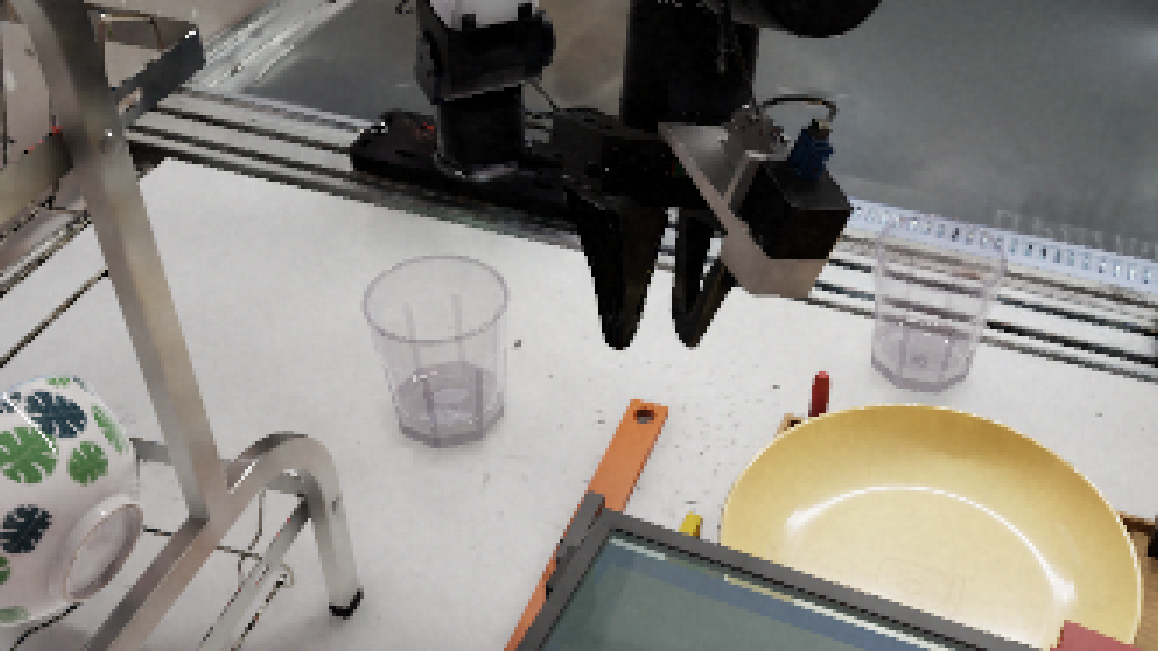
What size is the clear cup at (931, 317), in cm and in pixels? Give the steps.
Physical span ≈ 11.4 cm
Edge pixels: (921, 391), (946, 217)
Span in pixels = √((946 − 921)² + (391 − 217)²) = 176 px
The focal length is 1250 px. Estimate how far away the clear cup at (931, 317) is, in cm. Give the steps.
Depth = focal length × physical span ÷ span in pixels = 1250 × 11.4 ÷ 176 = 81.0 cm
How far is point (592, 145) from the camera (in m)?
0.520
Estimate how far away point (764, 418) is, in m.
0.781
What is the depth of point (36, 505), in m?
0.519
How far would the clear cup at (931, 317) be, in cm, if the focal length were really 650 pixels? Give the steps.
Depth = focal length × physical span ÷ span in pixels = 650 × 11.4 ÷ 176 = 42.1 cm
